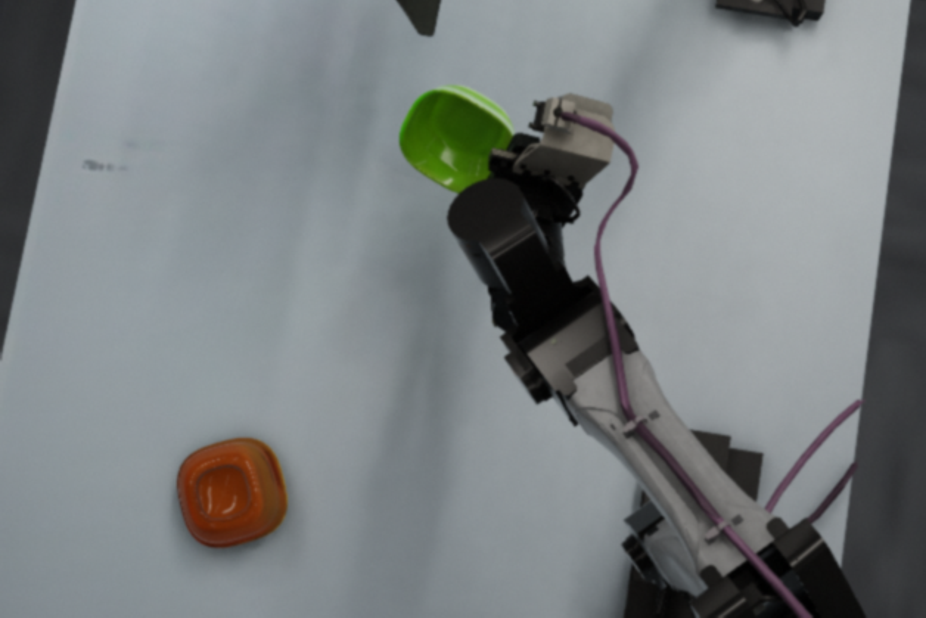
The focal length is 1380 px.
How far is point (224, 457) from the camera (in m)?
1.252
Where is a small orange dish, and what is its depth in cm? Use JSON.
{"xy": [223, 505], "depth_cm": 124.5}
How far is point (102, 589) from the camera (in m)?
1.276
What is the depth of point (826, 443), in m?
1.319
